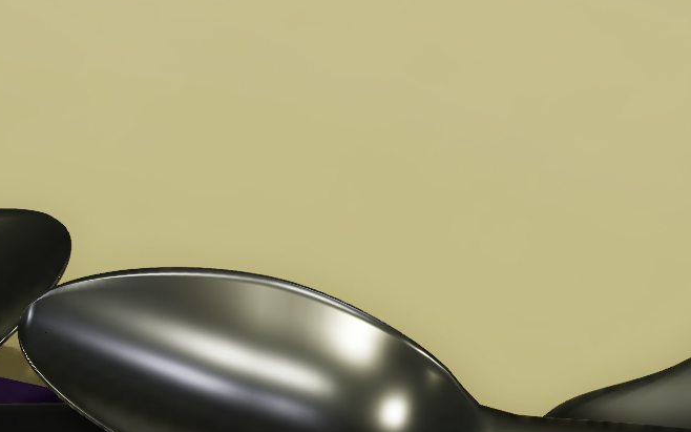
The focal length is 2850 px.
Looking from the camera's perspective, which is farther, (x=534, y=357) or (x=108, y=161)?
(x=108, y=161)

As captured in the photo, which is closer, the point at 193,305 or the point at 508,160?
the point at 193,305

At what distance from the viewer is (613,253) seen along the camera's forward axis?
0.42 meters

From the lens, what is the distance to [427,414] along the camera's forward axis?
0.38 metres

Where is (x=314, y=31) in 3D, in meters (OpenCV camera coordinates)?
(-0.005, -0.030, 0.464)

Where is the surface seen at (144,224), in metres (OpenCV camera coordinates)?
(-0.030, 0.001, 0.419)

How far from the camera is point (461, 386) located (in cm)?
37.7

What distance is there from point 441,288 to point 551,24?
76 millimetres

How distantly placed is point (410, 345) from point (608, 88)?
0.09 metres

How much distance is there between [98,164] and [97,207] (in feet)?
0.04

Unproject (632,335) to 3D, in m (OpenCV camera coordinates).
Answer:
(0.040, 0.017, 0.400)

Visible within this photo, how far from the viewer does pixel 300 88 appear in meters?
0.45

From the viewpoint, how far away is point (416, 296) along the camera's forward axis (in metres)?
0.41

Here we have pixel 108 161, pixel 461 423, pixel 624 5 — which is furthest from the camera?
pixel 624 5

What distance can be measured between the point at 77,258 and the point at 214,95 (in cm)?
4.8

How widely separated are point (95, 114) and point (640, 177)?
0.278ft

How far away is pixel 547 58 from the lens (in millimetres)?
459

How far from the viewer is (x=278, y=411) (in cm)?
37.4

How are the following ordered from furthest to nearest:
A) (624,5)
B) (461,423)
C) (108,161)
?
(624,5), (108,161), (461,423)

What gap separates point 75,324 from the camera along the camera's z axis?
0.37 metres

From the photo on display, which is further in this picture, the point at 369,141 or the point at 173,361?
the point at 369,141

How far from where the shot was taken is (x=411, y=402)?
1.241 ft
